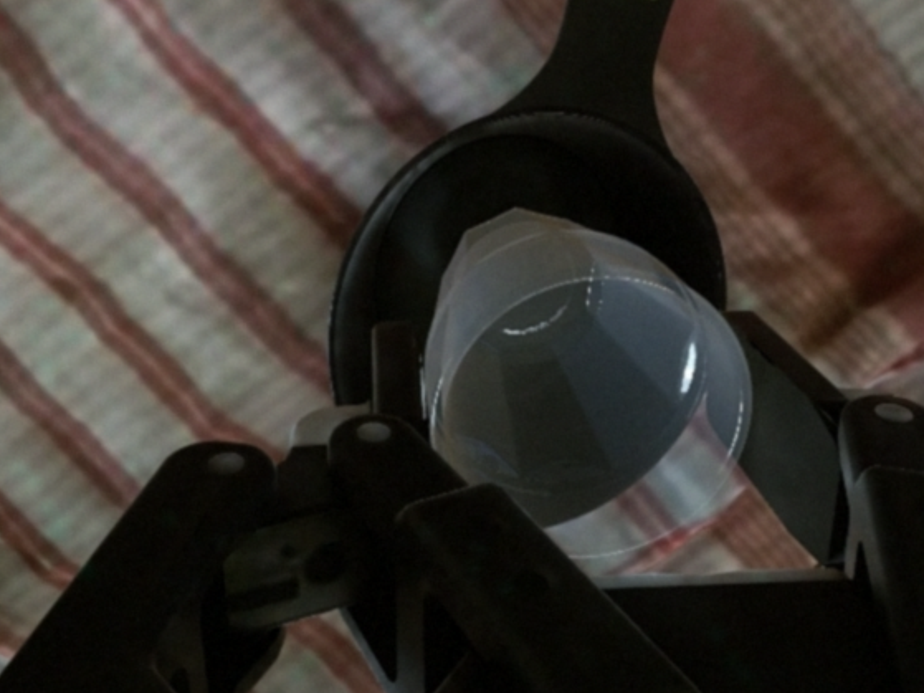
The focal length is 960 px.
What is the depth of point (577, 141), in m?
0.21
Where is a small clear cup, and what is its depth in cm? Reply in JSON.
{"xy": [564, 323], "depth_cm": 20.4}
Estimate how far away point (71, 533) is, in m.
0.24
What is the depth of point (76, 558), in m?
0.24
